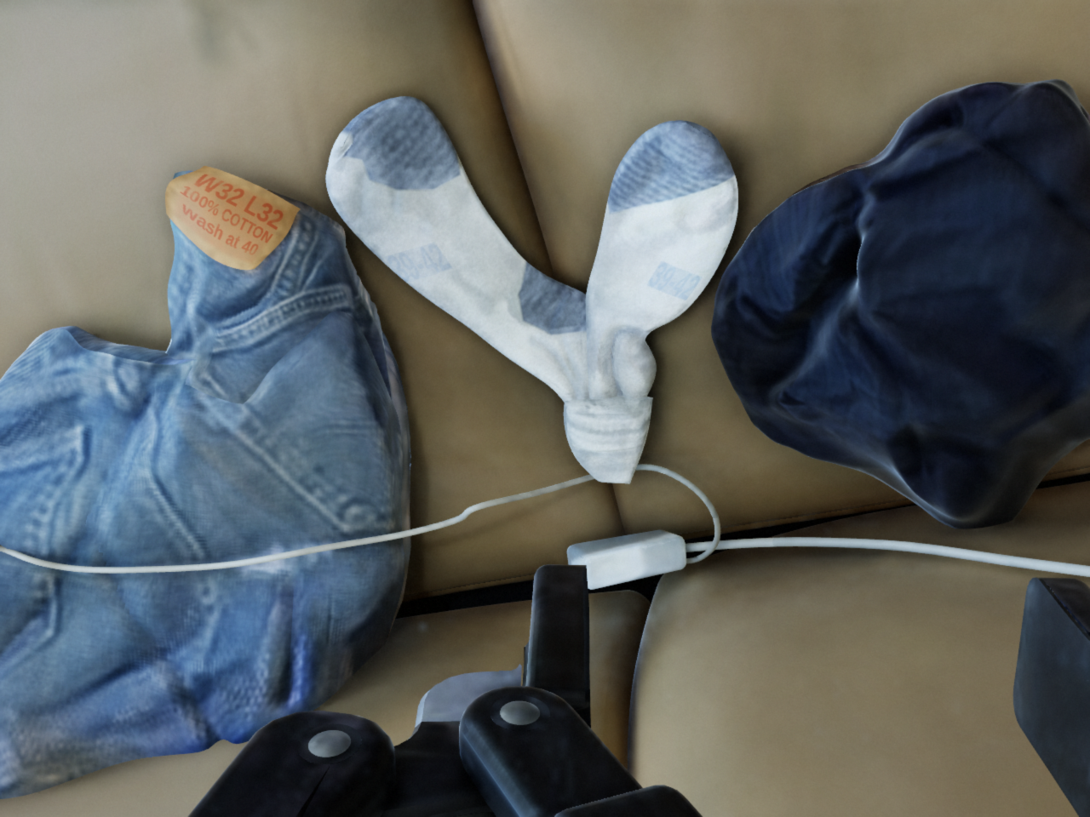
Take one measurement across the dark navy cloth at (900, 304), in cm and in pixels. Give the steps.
Physical size ≈ 22.1 cm
Edge pixels: (900, 125), (900, 493)
Apparent size = 493 - 125 = 368 px
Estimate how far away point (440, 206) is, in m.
0.718
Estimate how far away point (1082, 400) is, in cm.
63.5
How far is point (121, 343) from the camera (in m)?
0.758
